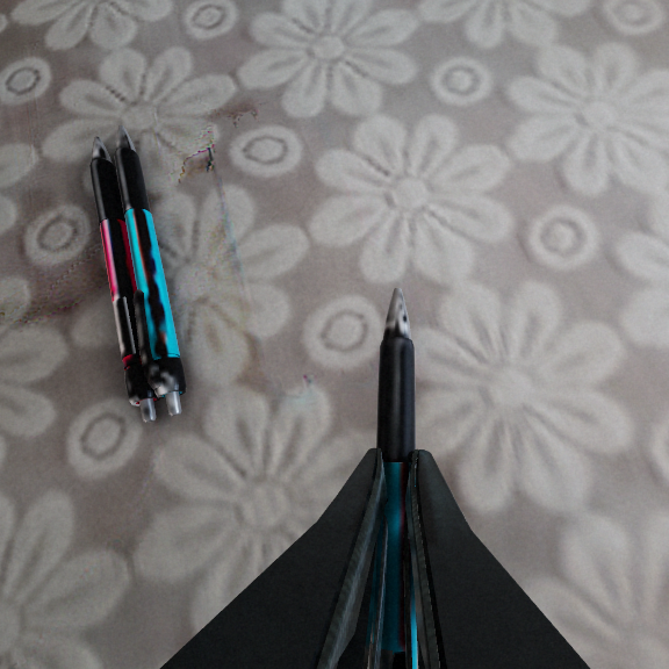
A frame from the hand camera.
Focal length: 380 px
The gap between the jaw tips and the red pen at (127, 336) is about 0.120 meters.
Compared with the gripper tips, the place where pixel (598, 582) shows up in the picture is lower.
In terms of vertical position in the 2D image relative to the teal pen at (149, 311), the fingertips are further down.
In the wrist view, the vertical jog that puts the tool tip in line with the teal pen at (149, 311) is 0.017 meters up.
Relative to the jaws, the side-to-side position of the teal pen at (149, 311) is 0.099 meters to the left.
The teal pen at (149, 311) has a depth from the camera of 0.151 meters.
